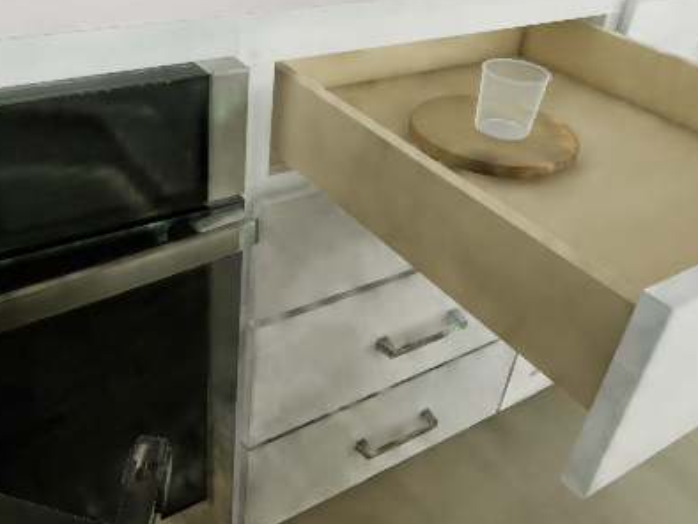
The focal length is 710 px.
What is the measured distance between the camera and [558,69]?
97.7cm

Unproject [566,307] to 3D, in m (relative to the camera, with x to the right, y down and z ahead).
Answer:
(0.141, 0.029, 0.477)

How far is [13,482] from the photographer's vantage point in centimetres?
71.1

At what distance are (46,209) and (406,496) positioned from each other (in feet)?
3.073

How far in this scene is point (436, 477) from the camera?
135.0 centimetres

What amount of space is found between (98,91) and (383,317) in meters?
0.525

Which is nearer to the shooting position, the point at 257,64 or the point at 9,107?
the point at 9,107

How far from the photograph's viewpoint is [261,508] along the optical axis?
1040 millimetres

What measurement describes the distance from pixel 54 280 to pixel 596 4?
727 millimetres

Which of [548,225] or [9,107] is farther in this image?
[548,225]

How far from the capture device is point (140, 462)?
0.345 metres

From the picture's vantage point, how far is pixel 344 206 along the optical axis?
65.7cm

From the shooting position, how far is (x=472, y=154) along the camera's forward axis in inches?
27.81

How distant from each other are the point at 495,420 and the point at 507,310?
102.5 cm

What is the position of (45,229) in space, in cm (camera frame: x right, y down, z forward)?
(-25.5, -2.7, 58.2)

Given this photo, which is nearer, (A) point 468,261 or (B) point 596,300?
(B) point 596,300

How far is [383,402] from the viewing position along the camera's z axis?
1.083 metres
